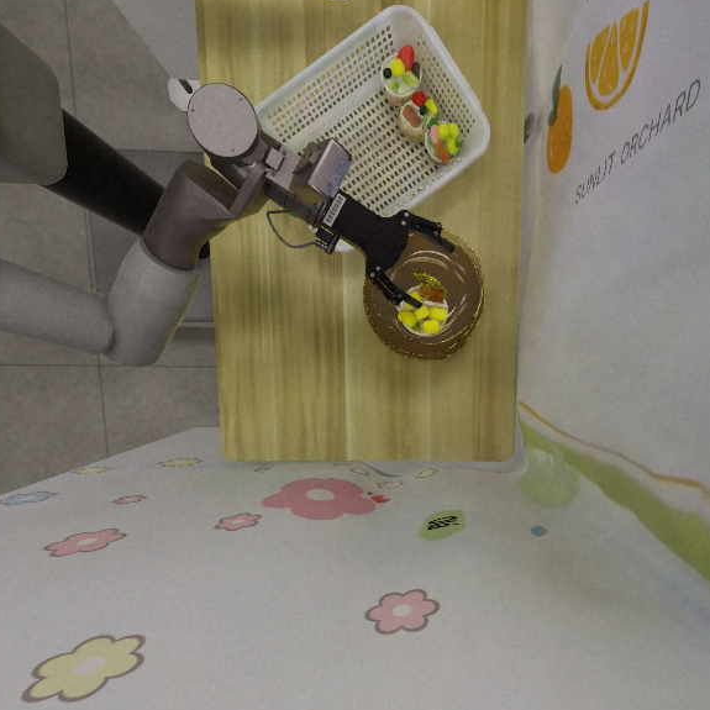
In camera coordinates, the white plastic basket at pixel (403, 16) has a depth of 78.5cm.
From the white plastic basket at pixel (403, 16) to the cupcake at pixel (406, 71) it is 6.9cm.
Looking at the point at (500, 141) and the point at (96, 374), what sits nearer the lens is the point at (500, 141).
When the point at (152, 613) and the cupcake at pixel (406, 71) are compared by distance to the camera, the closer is the point at (152, 613).
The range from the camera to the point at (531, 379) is 70.8cm.
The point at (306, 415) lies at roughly 87.9cm from the camera.
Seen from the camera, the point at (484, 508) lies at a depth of 54.5cm.
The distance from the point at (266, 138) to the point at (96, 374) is 145.5cm.
